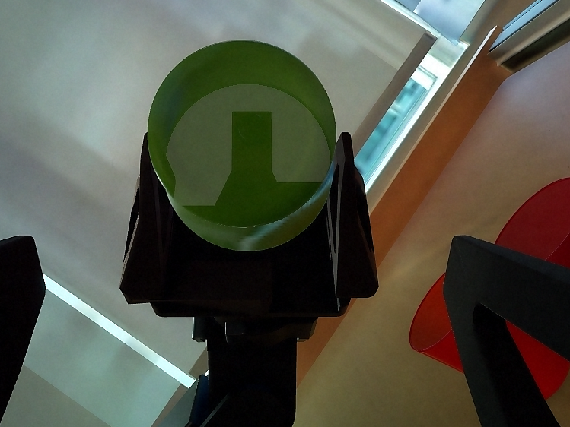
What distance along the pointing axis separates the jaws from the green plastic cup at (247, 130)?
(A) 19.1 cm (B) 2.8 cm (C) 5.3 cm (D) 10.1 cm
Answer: (C) 5.3 cm
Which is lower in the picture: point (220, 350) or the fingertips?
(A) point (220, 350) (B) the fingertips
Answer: (A) point (220, 350)
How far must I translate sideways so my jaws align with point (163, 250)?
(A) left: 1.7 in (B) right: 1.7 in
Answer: (A) left: 1.7 in
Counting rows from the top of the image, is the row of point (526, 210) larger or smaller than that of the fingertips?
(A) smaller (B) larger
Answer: (A) smaller
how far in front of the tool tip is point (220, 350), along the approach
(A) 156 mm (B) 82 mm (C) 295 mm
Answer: (A) 156 mm
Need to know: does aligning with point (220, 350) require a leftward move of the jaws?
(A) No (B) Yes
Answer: (B) Yes
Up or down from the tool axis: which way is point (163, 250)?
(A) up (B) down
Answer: (B) down
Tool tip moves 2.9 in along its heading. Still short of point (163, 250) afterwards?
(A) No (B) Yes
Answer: (B) Yes
